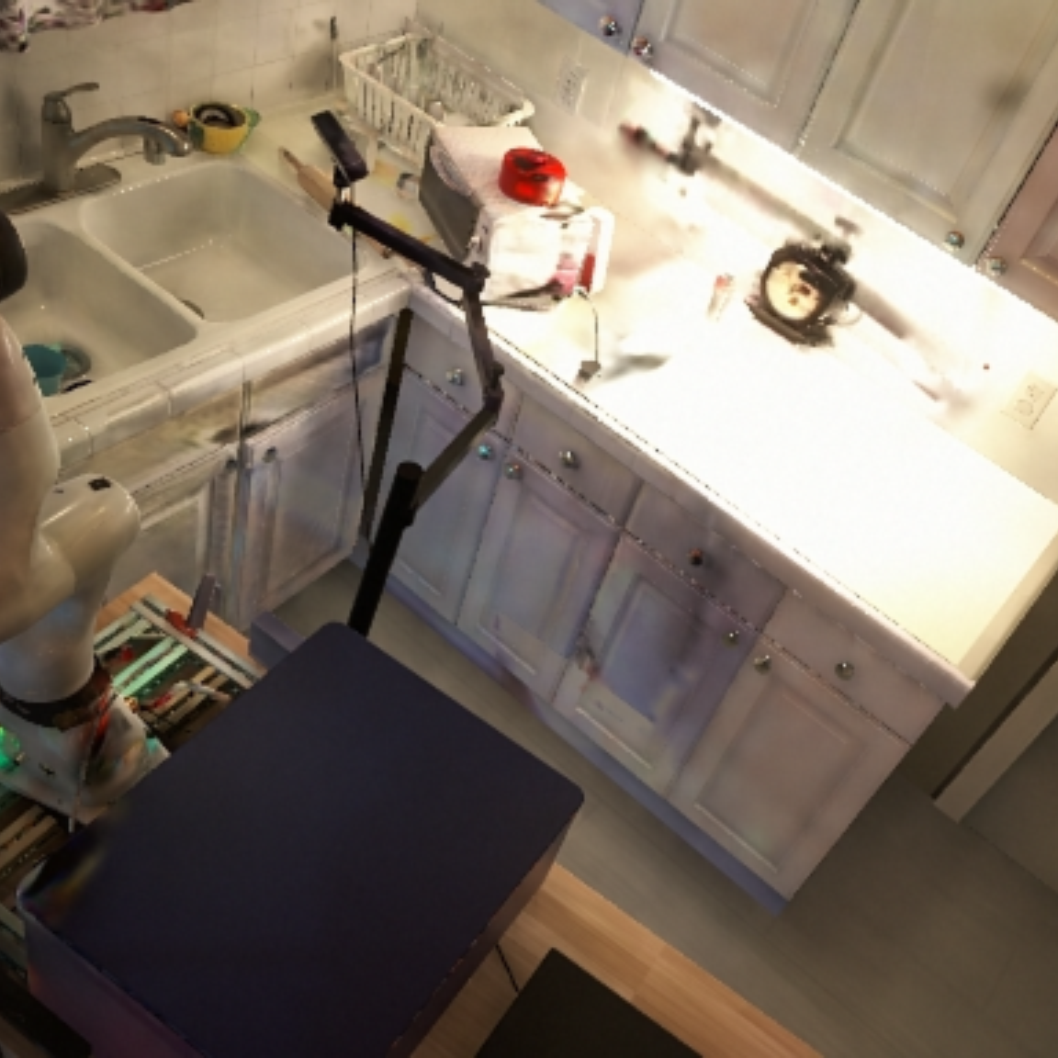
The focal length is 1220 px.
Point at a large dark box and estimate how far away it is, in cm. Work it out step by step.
Location: (337, 814)
Edges: (162, 1019), (431, 683)
Apparent span = √((431 − 162)² + (1019 − 683)²) = 430 px
Actual span ≈ 50.3 cm
Distance from the camera = focal length × actual span / apparent span = 1220 × 50.3 / 430 = 142.7 cm
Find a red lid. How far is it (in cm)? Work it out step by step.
Location: (524, 180)
Edges: (498, 170), (564, 183)
Apparent span = √((564 − 498)² + (183 − 170)²) = 67 px
Actual span ≈ 12.8 cm
Distance from the camera = focal length × actual span / apparent span = 1220 × 12.8 / 67 = 233.1 cm
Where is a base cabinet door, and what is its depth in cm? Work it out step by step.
Location: (783, 811)
Edges: (713, 714), (850, 823)
Apparent span = √((850 − 713)² + (823 − 714)²) = 175 px
Actual span ≈ 34.1 cm
Distance from the camera = focal length × actual span / apparent span = 1220 × 34.1 / 175 = 237.7 cm
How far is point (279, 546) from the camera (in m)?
2.62
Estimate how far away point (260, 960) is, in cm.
127.9
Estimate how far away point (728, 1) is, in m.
2.09
